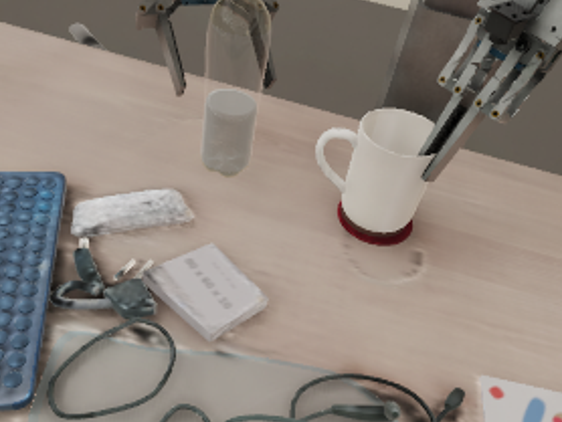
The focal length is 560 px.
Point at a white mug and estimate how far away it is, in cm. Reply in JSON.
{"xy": [381, 140], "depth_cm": 60.7}
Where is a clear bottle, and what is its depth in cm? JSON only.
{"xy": [239, 41], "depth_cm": 51.4}
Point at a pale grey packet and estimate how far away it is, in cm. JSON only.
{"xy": [140, 206], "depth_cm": 58.0}
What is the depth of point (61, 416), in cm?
41.4
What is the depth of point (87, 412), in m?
0.41
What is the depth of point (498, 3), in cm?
47.3
